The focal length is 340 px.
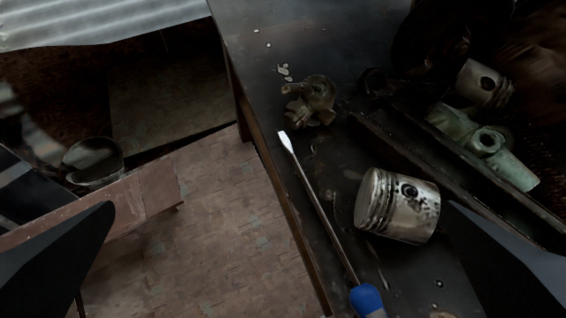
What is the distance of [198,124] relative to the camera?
1185mm

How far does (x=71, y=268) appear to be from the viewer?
8.0 centimetres

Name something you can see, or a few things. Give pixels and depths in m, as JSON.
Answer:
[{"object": "silver piston", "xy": [485, 92], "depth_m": 0.295}, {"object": "blue handled screwdriver", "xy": [366, 300], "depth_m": 0.241}]

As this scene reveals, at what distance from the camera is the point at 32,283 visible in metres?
0.07

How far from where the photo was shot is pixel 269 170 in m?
0.81

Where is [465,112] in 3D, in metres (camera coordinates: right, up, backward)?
(0.168, 0.043, -0.309)

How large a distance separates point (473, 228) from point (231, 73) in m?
0.80

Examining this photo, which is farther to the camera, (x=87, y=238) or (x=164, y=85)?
(x=164, y=85)

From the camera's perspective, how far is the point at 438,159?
0.30 metres

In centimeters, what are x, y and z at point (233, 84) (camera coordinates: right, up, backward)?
(-12.7, 19.3, -86.9)

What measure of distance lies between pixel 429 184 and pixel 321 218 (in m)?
0.09

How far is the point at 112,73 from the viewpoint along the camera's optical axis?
127.7 cm

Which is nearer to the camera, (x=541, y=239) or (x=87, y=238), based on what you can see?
(x=87, y=238)

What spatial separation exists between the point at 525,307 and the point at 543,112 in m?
0.31

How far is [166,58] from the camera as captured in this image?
131.5 centimetres

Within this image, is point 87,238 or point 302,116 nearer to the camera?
point 87,238

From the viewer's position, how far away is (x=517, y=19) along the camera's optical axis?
12.32 inches

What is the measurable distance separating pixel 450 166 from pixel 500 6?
0.452 ft
